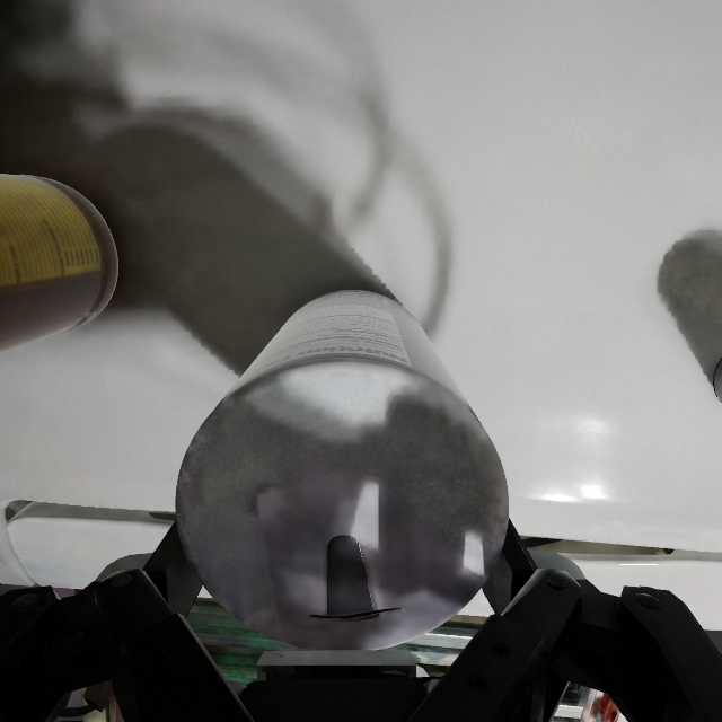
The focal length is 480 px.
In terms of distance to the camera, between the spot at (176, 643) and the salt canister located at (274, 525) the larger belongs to the salt canister located at (274, 525).
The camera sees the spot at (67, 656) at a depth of 10.6 centimetres.
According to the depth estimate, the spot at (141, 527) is 29.6 centimetres from the camera.
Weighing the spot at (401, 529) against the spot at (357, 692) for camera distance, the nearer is the spot at (357, 692).
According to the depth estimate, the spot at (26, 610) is 10.3 centimetres from the camera.
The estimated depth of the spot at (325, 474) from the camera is 12.0 centimetres.
